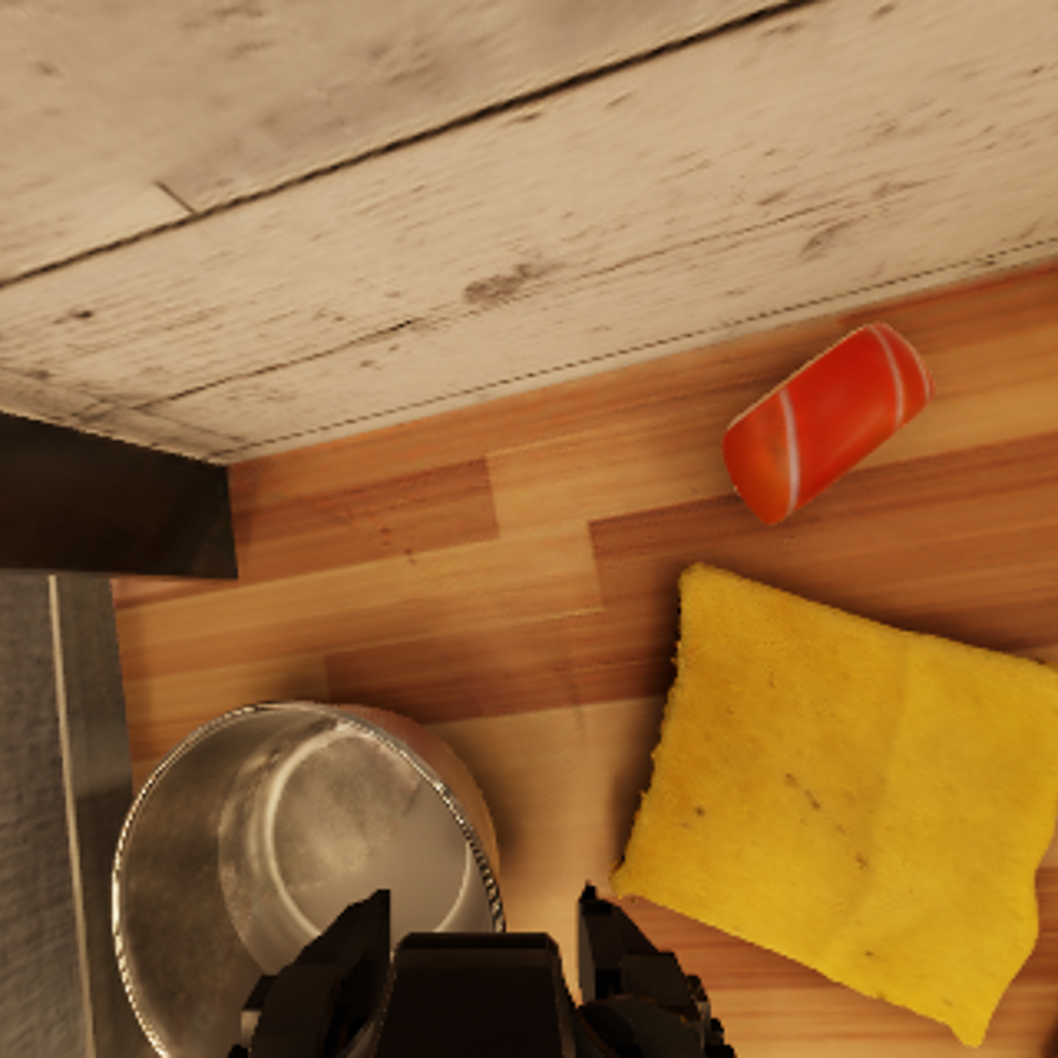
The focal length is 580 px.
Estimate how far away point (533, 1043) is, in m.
0.08
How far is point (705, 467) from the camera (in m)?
0.19
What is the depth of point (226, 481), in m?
0.23
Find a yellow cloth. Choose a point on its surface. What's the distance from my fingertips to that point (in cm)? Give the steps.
Where the fingertips would meet: at (485, 920), depth ≈ 15.9 cm
Yellow cloth: at (857, 841), depth ≈ 16.0 cm
Forward = object depth - fingertip depth = 16.0 - 15.9 = 0.1 cm
Right of the fingertips ≈ 10.2 cm
Down from the fingertips ≈ -2.2 cm
Total distance = √(forward² + right² + down²) = √(0.1² + 10.2² + (-2.2)²) = 10.4 cm
